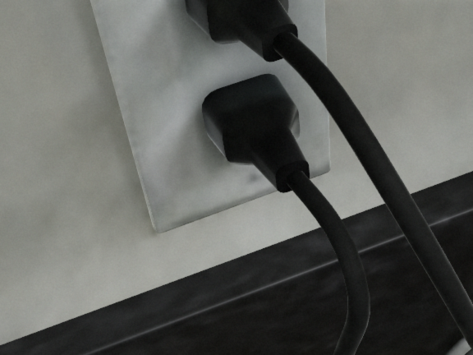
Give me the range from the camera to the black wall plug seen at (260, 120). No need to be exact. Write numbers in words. Twenty centimetres.
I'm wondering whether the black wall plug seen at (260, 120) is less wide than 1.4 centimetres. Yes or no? No.
